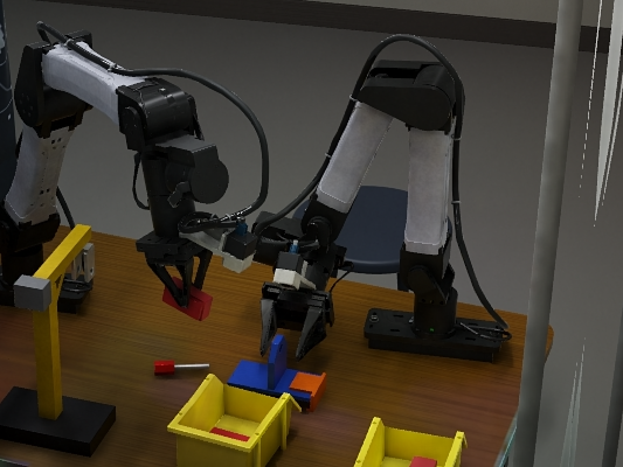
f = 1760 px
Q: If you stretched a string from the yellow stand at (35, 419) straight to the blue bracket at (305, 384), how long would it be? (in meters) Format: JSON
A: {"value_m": 0.37}
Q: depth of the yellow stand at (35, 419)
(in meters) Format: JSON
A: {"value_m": 2.35}
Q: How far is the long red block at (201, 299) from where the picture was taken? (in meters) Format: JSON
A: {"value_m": 2.27}
